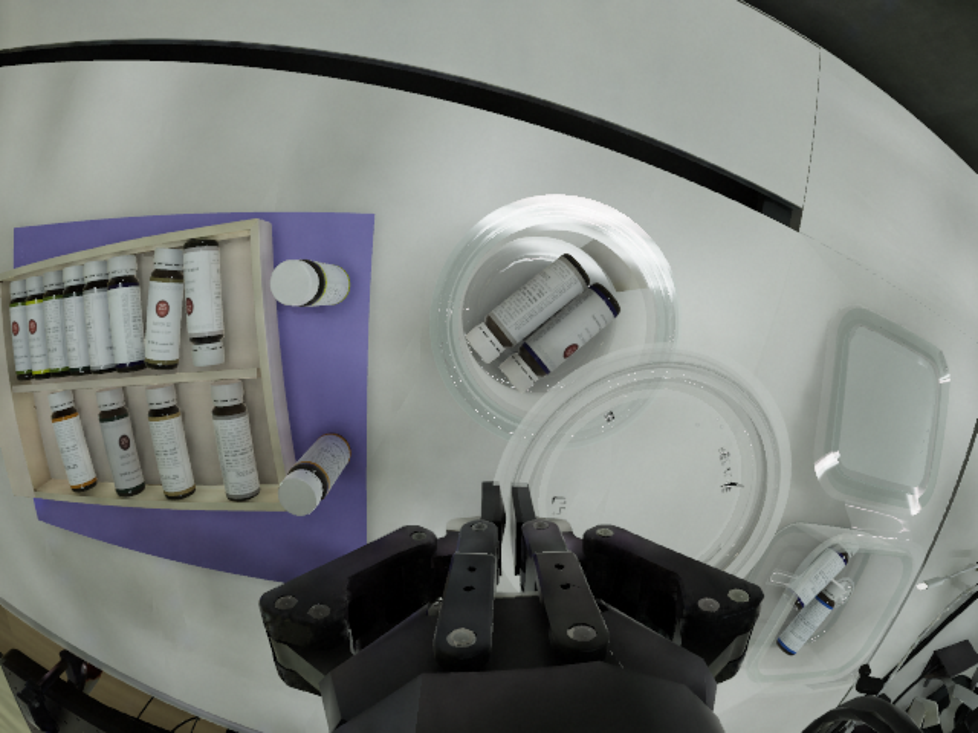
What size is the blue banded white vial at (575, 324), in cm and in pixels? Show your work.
Physical size ≈ 6.4 cm
Edge pixels: (527, 365), (611, 294)
Size in the image = sqrt((611 - 527)^2 + (365 - 294)^2) = 110 px
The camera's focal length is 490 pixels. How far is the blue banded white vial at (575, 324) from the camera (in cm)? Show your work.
Depth = focal length * physical size / size in the image = 490 * 6.4 / 110 = 28.5 cm
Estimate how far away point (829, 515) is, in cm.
34.0
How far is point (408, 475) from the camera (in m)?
0.312
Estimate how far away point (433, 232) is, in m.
0.290
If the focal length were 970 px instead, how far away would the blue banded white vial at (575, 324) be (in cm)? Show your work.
Depth = focal length * physical size / size in the image = 970 * 6.4 / 110 = 56.4 cm
